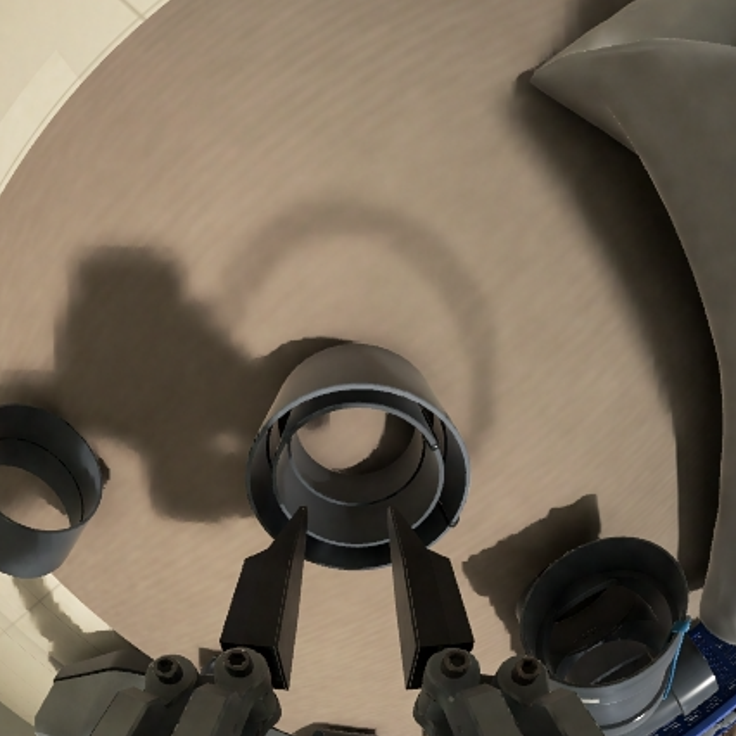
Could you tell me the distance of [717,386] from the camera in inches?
8.50

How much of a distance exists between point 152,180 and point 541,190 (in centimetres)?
20.8

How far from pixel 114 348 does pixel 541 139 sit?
268 millimetres

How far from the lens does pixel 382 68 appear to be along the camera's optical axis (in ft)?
0.508

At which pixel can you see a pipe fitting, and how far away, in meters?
[643, 574], 0.190 meters

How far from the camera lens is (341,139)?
16.5 centimetres

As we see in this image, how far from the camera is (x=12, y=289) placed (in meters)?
0.172

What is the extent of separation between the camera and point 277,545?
0.090 m

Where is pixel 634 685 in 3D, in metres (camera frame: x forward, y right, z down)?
(0.117, 0.143, 0.166)

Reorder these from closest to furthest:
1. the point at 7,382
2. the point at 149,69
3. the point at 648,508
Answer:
the point at 149,69 < the point at 7,382 < the point at 648,508

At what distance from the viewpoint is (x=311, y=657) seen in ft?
0.880

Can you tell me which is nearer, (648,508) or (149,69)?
(149,69)

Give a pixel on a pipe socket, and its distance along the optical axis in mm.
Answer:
(9, 548), 127 mm

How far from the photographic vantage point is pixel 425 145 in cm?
16.8

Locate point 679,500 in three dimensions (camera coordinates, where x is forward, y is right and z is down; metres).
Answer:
(0.244, 0.274, 0.116)

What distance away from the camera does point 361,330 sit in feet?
0.632

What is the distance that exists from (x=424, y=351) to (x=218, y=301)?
0.110 meters

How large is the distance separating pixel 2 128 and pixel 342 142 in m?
0.481

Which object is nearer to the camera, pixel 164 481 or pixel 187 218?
pixel 187 218
